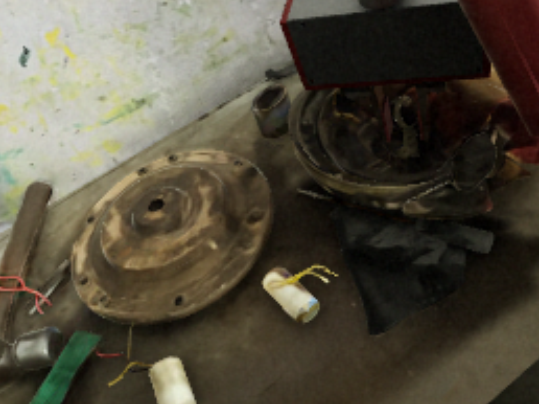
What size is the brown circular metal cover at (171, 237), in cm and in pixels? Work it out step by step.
Physical span ≈ 21.6 cm
Endpoints: (75, 286), (271, 188)
Span in pixels = √((271 - 75)² + (286 - 188)²) = 219 px
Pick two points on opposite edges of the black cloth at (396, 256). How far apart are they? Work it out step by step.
Physical span ≈ 9.0 cm
Endpoints: (351, 272), (444, 240)
Span in pixels = √((444 - 351)² + (272 - 240)²) = 98 px
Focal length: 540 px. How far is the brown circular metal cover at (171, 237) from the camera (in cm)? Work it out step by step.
Distance = focal length × physical span / span in pixels = 540 × 21.6 / 219 = 53.3 cm
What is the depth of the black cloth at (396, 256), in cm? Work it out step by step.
Distance = focal length × physical span / span in pixels = 540 × 9.0 / 98 = 49.6 cm
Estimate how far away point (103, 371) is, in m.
0.497
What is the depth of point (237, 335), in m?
0.486
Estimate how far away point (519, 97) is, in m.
0.313
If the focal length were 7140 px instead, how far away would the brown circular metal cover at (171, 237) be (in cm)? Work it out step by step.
Distance = focal length × physical span / span in pixels = 7140 × 21.6 / 219 = 704.2 cm
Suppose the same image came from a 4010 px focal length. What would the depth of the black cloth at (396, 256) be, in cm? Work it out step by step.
Distance = focal length × physical span / span in pixels = 4010 × 9.0 / 98 = 368.3 cm
